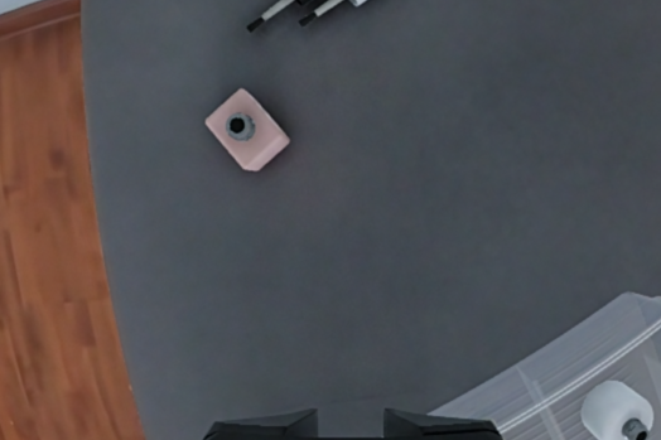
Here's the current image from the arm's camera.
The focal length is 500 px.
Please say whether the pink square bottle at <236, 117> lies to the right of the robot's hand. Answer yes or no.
No
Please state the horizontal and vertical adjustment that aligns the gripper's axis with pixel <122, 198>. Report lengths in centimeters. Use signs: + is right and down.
(-12.9, -8.4)
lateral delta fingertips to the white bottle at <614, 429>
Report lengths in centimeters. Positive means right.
14.7
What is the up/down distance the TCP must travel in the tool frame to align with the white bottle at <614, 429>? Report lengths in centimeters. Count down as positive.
4.4
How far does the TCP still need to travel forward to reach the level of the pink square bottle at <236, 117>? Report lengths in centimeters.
4.5
